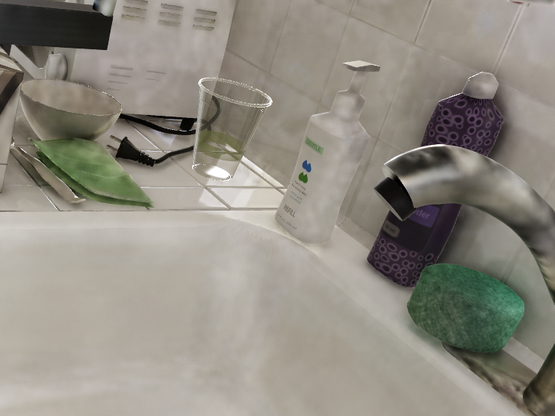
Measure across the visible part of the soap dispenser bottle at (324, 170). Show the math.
Real size ≈ 20.5 cm
Opposite edges: (299, 240), (364, 61)
Size in the image = √((364 - 299)² + (240 - 61)²) = 190 px
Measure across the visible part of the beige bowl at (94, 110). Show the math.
Real size ≈ 12.2 cm
Opposite edges: (22, 109), (121, 110)
Size in the image = √((121 - 22)² + (110 - 109)²) = 99 px
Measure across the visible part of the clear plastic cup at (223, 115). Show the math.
Real size ≈ 12.9 cm
Opposite edges: (195, 171), (240, 83)
Size in the image = √((240 - 195)² + (171 - 83)²) = 99 px
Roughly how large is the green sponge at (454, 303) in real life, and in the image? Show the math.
Real size ≈ 9.9 cm
Opposite edges: (415, 285), (514, 331)
Size in the image = √((514 - 415)² + (331 - 285)²) = 109 px
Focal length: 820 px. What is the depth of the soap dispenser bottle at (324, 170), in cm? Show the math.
Depth = focal length × real size / size in the image = 820 × 20.5 / 190 = 88.5 cm
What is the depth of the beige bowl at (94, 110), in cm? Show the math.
Depth = focal length × real size / size in the image = 820 × 12.2 / 99 = 101.1 cm
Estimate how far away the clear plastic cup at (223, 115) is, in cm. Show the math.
Depth = focal length × real size / size in the image = 820 × 12.9 / 99 = 106.8 cm
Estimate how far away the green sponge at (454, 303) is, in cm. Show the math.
Depth = focal length × real size / size in the image = 820 × 9.9 / 109 = 74.5 cm
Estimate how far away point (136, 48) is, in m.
1.071
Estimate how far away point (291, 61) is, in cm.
107.6
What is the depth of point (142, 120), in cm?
116.2
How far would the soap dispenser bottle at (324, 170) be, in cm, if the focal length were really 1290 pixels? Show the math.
Depth = focal length × real size / size in the image = 1290 × 20.5 / 190 = 139.2 cm
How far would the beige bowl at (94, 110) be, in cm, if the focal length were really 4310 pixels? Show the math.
Depth = focal length × real size / size in the image = 4310 × 12.2 / 99 = 531.1 cm
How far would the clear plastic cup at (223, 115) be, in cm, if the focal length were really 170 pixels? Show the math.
Depth = focal length × real size / size in the image = 170 × 12.9 / 99 = 22.2 cm
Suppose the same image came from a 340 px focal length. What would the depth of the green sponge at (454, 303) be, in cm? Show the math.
Depth = focal length × real size / size in the image = 340 × 9.9 / 109 = 30.9 cm
